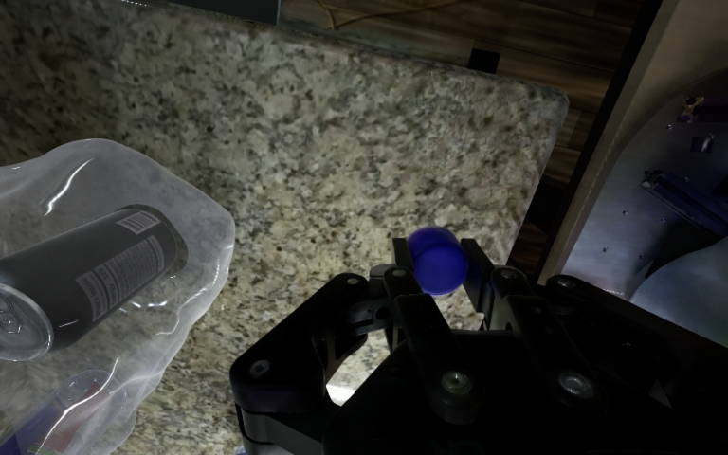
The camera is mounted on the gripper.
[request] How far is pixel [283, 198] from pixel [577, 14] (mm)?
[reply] 1216 mm
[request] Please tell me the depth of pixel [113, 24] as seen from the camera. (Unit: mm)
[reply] 230 mm
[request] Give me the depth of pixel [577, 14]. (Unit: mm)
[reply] 986 mm
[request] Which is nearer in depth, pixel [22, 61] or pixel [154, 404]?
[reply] pixel [22, 61]
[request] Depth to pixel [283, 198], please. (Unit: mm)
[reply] 274 mm
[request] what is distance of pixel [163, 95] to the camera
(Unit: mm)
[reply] 247 mm
